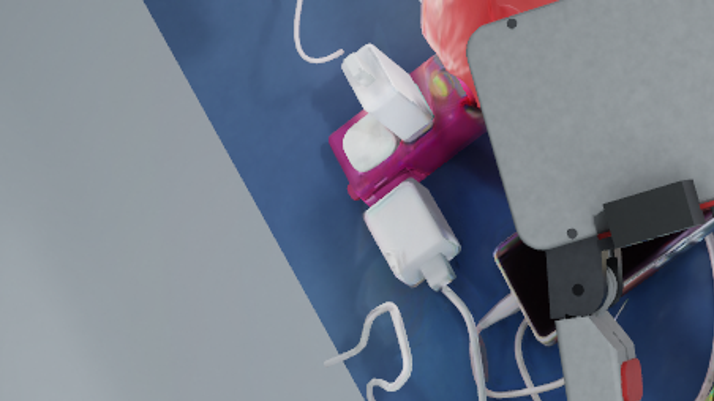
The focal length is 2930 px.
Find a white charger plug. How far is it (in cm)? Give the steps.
Location: (411, 245)
Endpoints: (380, 250), (442, 214)
Span in the image = sqrt((442 - 380)**2 + (250 - 214)**2) = 72 px
True span ~ 4.5 cm
Distance from the camera = focal length * true span / span in the image = 2930 * 4.5 / 72 = 183.1 cm
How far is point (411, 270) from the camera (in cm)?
184.0
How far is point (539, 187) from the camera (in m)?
1.419
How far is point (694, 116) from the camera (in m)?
1.394
